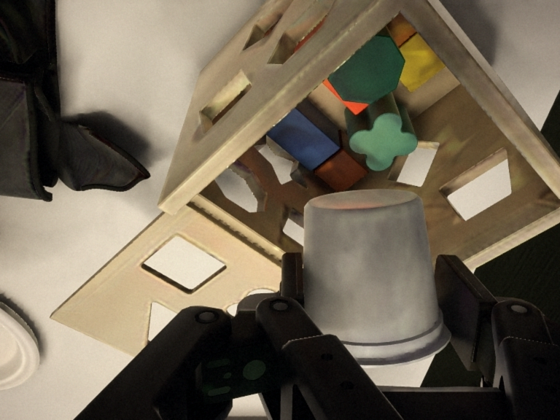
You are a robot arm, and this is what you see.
Who is nearer to the camera, the point at (24,268) or the point at (440,19)?
[a] the point at (440,19)
[b] the point at (24,268)
a
How far is the point at (227,345) from where the picture was taken?
[a] 55.6 cm
[b] 11.5 cm
[c] 25.3 cm
[d] 5.2 cm
b
Depth of the point at (49,198) from the viewer?
[a] 35.9 cm
[b] 19.8 cm
a
